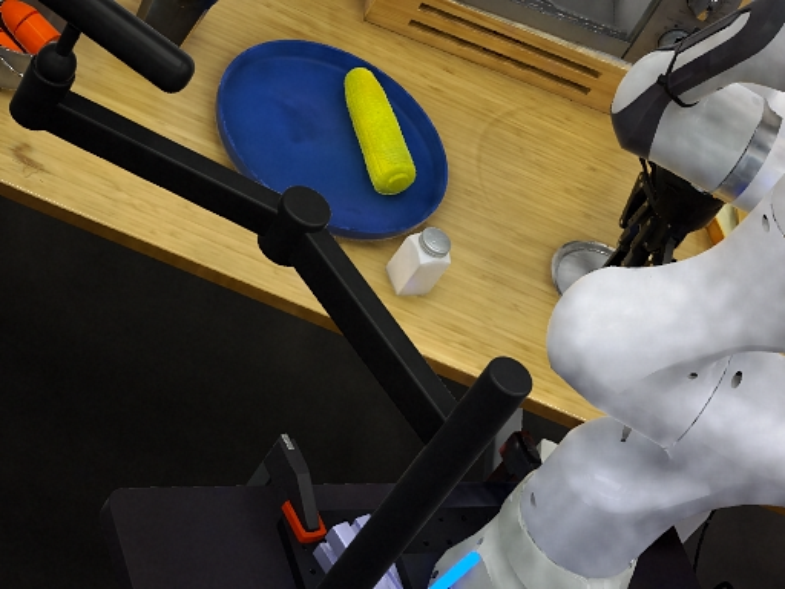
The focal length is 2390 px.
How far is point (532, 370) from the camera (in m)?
2.258
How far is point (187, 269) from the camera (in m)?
2.162
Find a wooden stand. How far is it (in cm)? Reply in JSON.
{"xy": [492, 55], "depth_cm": 250.5}
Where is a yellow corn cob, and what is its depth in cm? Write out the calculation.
Location: (385, 135)
Edges: (357, 137), (398, 122)
Span in pixels = sqrt((398 - 357)^2 + (137 - 122)^2) = 44 px
True span: about 4.2 cm
Depth = focal length * true span / span in pixels = 2390 * 4.2 / 44 = 228.1 cm
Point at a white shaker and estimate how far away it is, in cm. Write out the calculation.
Location: (405, 266)
Edges: (395, 293), (443, 231)
Span in pixels = sqrt((443 - 395)^2 + (293 - 231)^2) = 78 px
True span: about 7.6 cm
Depth = focal length * true span / span in pixels = 2390 * 7.6 / 78 = 232.9 cm
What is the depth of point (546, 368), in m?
2.268
